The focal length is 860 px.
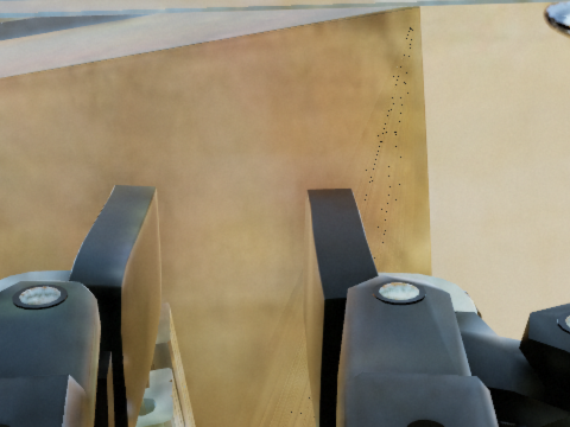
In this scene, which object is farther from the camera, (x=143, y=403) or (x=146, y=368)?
(x=143, y=403)

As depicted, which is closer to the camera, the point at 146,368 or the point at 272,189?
the point at 146,368

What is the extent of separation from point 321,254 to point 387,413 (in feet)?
0.154

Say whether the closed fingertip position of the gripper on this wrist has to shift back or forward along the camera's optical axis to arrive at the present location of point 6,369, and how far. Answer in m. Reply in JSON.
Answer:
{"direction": "back", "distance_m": 0.061}

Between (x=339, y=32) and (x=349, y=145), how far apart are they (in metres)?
0.022

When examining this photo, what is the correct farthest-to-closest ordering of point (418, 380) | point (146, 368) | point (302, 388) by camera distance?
point (302, 388), point (146, 368), point (418, 380)

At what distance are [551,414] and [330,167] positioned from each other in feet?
0.279

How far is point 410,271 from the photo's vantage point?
6.94 inches

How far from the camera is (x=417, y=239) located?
173mm

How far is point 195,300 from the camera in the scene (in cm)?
17.2

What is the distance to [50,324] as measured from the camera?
85 mm

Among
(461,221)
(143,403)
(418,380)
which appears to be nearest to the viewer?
(418,380)

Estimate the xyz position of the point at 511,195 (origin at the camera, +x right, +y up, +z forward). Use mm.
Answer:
(291, 24, 1114)

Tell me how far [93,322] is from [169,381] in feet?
0.208

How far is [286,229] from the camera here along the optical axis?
16.8 centimetres

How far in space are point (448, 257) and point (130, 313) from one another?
1.063 m

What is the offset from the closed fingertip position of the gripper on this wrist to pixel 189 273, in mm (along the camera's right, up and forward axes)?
(-10, -6, 31)

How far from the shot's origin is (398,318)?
3.43 inches

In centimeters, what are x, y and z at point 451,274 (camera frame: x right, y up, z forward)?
(22.3, -8.2, 115.6)

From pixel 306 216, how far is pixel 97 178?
1.81 inches

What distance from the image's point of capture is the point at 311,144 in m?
0.161

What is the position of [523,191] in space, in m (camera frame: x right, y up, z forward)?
(0.306, 0.028, 1.114)

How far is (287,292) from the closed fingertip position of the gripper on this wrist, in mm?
39

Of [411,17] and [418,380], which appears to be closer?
[418,380]

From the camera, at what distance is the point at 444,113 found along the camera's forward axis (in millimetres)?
1051

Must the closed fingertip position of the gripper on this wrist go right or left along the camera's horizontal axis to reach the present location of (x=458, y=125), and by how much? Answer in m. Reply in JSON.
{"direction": "right", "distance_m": 0.223}

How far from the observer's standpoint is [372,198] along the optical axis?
0.551 feet
